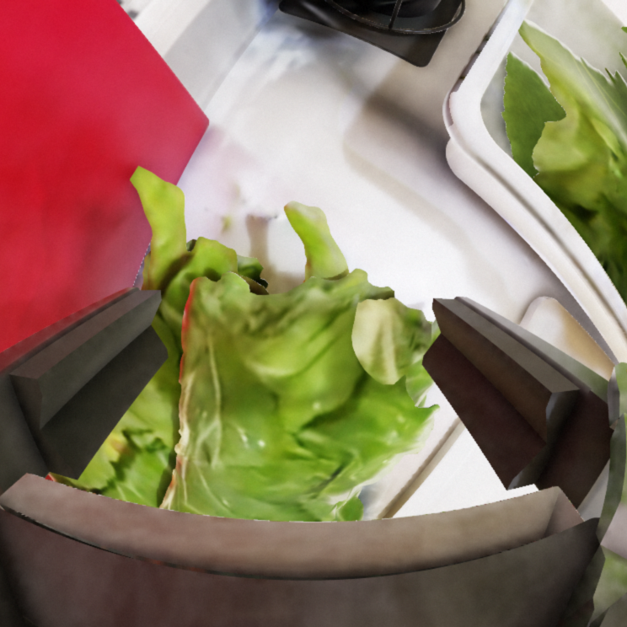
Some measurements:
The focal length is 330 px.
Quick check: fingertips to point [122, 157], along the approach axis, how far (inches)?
Approx. 0.9 in
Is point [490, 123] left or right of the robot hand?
Right
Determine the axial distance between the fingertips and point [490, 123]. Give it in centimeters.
Approx. 8.3 cm
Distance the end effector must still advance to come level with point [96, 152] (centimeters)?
Approx. 0.7 cm
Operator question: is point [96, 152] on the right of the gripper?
No
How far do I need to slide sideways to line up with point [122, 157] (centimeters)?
Left 7.1 cm
